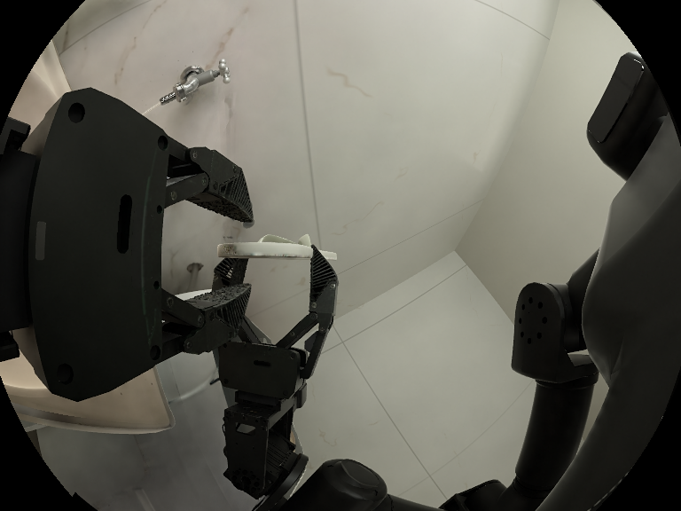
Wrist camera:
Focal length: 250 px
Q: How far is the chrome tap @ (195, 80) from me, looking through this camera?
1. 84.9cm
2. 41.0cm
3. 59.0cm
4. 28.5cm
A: 4
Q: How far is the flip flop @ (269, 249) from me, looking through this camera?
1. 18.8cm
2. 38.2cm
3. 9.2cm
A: 1
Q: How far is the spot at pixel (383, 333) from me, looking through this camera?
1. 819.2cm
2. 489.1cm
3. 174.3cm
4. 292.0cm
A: 3
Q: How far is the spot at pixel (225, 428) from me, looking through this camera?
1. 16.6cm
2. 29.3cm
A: 1
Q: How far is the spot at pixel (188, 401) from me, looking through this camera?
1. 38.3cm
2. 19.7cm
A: 1
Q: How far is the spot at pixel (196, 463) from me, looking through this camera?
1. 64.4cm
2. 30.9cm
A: 2
